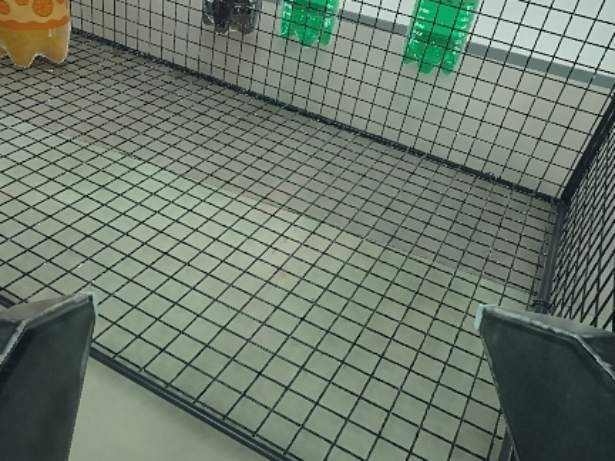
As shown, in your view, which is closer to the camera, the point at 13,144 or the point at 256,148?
the point at 13,144

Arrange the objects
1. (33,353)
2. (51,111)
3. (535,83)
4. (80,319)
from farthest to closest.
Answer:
(535,83) > (51,111) > (80,319) > (33,353)

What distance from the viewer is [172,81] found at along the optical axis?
44.5 cm

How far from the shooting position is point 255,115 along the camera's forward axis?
0.412 meters

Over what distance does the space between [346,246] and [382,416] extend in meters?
0.103

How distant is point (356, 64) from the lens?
548mm

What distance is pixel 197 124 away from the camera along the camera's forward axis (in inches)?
15.48

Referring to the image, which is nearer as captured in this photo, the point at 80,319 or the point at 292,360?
the point at 80,319

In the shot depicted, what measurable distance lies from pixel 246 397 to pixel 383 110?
0.315 meters

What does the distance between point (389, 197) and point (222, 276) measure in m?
0.129

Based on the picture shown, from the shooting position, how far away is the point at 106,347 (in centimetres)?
21.7

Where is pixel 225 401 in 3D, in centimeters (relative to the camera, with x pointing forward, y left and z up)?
(21.4, 3.2, -6.6)

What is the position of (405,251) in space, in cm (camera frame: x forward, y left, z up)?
(31.5, -5.4, -1.1)

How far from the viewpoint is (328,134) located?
0.415 m

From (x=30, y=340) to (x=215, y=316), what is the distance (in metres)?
0.178

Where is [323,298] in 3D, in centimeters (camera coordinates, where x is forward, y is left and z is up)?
(27.1, -0.8, -3.3)

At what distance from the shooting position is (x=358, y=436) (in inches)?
8.36

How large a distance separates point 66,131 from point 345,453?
26.9cm

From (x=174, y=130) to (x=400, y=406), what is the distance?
0.244 metres

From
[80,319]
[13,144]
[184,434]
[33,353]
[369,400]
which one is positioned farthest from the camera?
[13,144]

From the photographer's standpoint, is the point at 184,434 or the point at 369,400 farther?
the point at 369,400

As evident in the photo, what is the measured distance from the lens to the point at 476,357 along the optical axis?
257 millimetres

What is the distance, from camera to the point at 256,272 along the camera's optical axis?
277 mm
